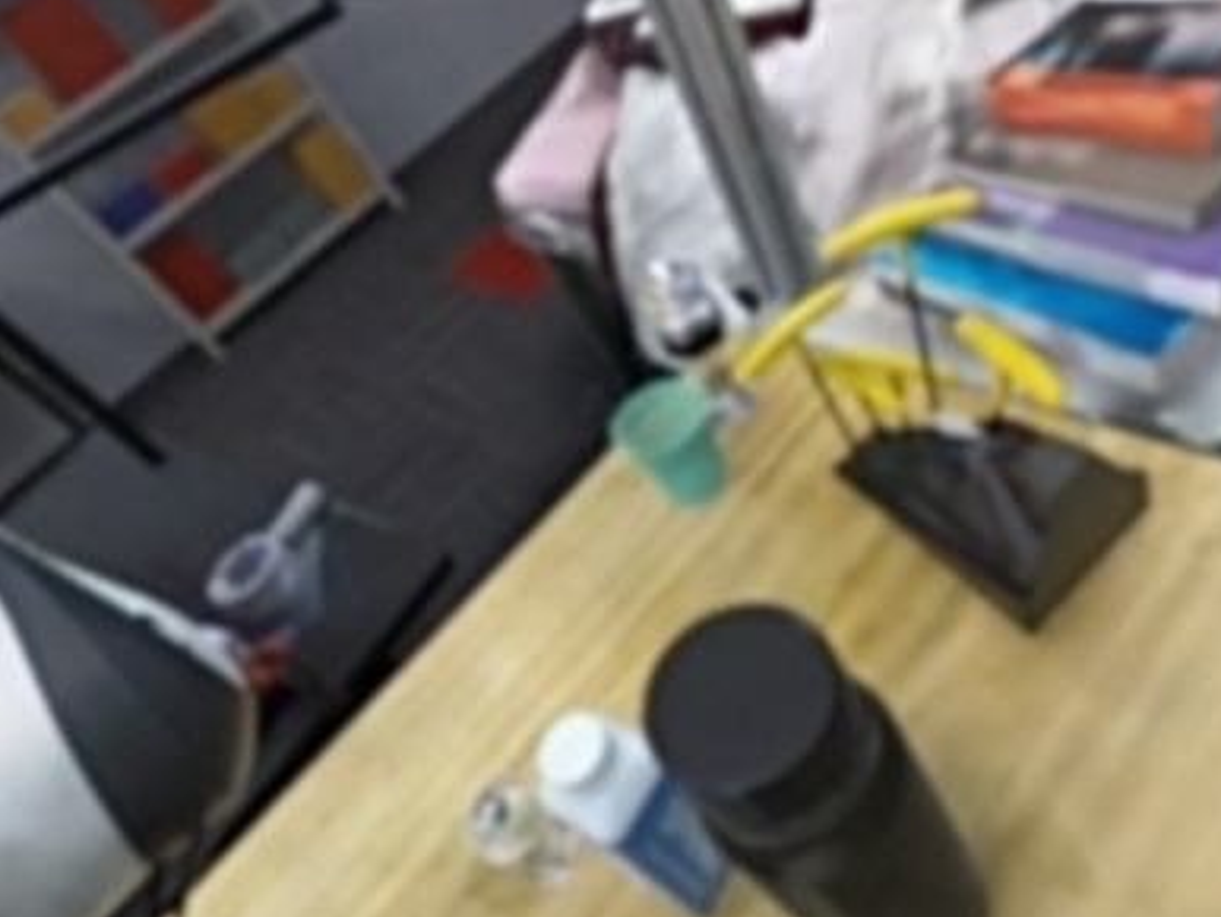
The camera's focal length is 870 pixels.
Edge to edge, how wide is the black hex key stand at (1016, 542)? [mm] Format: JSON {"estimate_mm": 130}
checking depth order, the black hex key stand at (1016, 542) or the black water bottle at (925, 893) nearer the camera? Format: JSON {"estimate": "black water bottle"}
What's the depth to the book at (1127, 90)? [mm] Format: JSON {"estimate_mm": 626}
